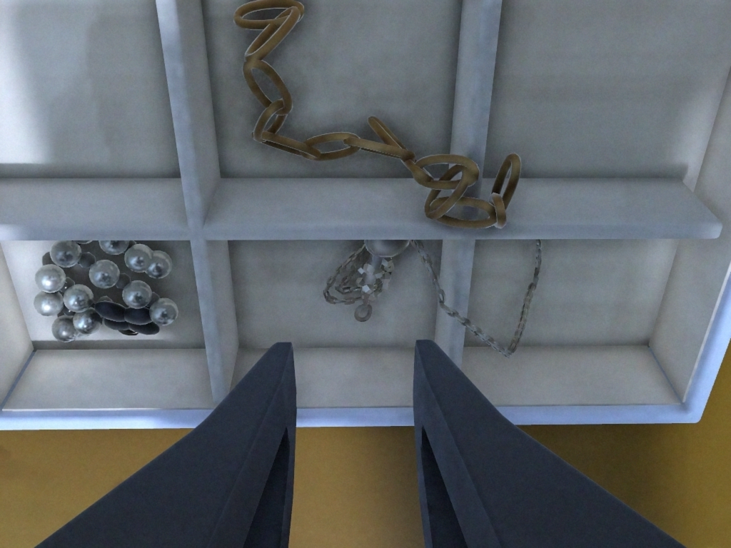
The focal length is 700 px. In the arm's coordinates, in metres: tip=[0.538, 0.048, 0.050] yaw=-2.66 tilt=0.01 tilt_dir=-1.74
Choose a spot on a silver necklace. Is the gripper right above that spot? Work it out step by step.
Silver necklace: at (368, 292)
Going straight down, the gripper lands at: (352, 274)
Error right in the picture ≈ 0.004 m
Error up in the picture ≈ -0.002 m
Picture right, in the arm's axes = (cos(yaw), sin(yaw)) = (cos(-2.66), sin(-2.66)) = (-0.886, -0.463)
Picture up, in the arm's axes = (-sin(yaw), cos(yaw)) = (0.463, -0.886)
Move = error right × picture right + error up × picture up = 0.004 × (-0.886, -0.463) + (-0.002) × (0.463, -0.886) = (-0.004, 0.000) m
Target = tip + move = (0.538, 0.048) + (-0.004, 0.000) = (0.534, 0.048) m
Distance to move = √((-0.004)² + 0.000²) = 0.004 m
Lined up (within 0.02 m)? 0.004 < 0.02, so yes
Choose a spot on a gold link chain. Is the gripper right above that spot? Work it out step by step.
Gold link chain: at (492, 207)
Going straight down, the gripper lands at: (352, 274)
Error right in the picture ≈ 0.023 m
Error up in the picture ≈ 0.029 m
Picture right, in the arm's axes = (cos(yaw), sin(yaw)) = (cos(-2.66), sin(-2.66)) = (-0.886, -0.463)
Picture up, in the arm's axes = (-sin(yaw), cos(yaw)) = (0.463, -0.886)
Move = error right × picture right + error up × picture up = 0.023 × (-0.886, -0.463) + 0.029 × (0.463, -0.886) = (-0.007, -0.036) m
Target = tip + move = (0.538, 0.048) + (-0.007, -0.036) = (0.531, 0.012) m
Distance to move = √((-0.007)² + (-0.036)²) = 0.037 m
Lined up (within 0.02 m)? 0.037 ≥ 0.02, so no
